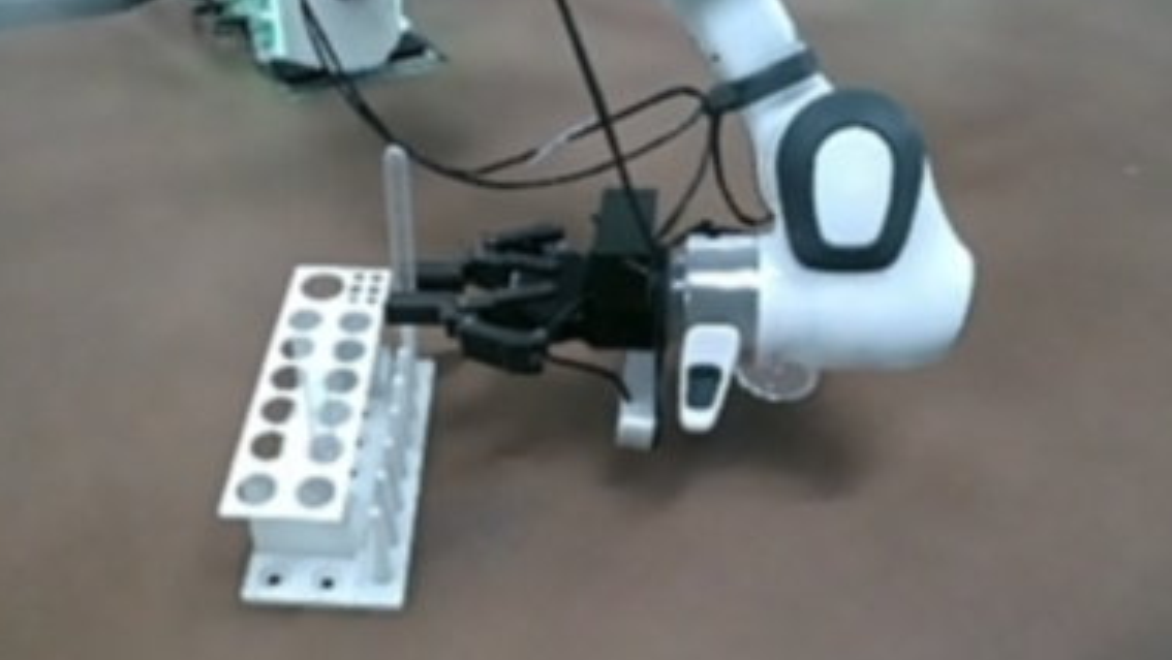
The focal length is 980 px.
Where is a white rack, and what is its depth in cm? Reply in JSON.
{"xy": [305, 525], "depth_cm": 62.1}
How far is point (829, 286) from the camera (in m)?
0.602
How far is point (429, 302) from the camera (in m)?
0.668
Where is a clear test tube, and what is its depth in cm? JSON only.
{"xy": [404, 249], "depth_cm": 66.0}
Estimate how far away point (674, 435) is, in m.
0.748
